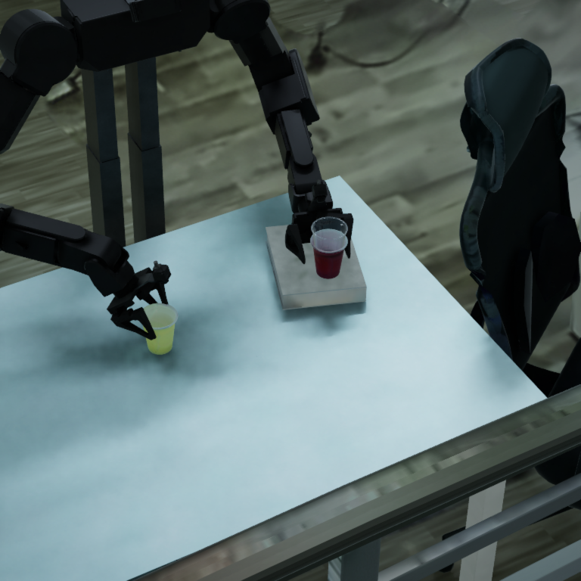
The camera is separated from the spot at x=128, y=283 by 3.09 metres.
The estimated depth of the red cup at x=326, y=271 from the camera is 3.28 metres.
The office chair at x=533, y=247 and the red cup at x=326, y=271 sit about 0.47 metres from each other.
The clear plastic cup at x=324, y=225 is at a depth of 3.27 metres.
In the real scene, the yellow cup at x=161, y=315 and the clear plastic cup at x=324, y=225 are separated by 0.38 metres, point to point.
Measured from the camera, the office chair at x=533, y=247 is 3.44 metres away.
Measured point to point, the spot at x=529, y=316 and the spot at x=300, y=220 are 0.51 metres apart.
